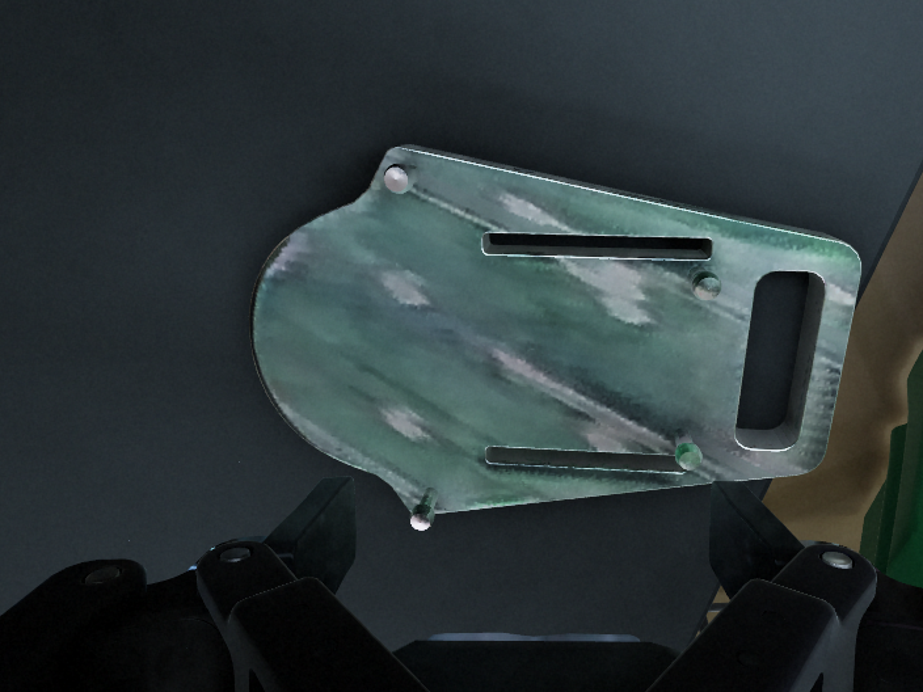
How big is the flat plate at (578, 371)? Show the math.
True size ≈ 28.2 cm
Edges: (250, 301), (831, 426)
Apparent size = √((831 − 250)² + (426 − 301)²) = 594 px
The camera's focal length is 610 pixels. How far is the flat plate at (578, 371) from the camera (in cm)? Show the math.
Depth = focal length × true size ÷ apparent size = 610 × 28.2 ÷ 594 = 29.0 cm
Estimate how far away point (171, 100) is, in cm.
28.5
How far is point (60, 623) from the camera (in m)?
0.08
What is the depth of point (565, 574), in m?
0.35
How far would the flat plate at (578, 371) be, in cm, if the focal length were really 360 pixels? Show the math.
Depth = focal length × true size ÷ apparent size = 360 × 28.2 ÷ 594 = 17.1 cm
